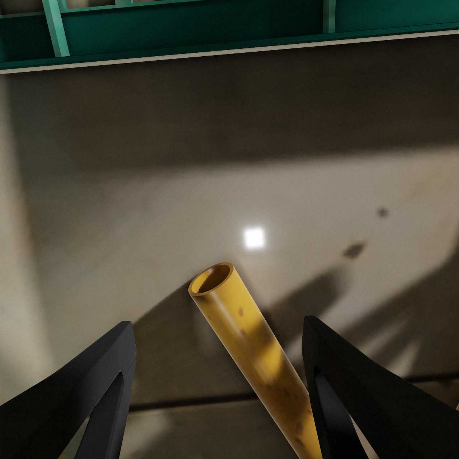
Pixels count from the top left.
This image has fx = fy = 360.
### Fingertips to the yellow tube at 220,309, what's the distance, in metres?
Something like 0.017 m.

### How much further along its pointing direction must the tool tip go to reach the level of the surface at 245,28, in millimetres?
The surface at 245,28 is 39 mm ahead.

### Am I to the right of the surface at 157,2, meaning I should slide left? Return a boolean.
true

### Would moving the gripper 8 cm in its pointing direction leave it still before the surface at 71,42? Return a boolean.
false

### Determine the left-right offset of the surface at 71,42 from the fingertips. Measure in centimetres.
From here, 4.4 cm to the left.

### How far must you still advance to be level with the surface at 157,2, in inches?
Approx. 1.5 in.

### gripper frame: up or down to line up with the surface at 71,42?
It's up.

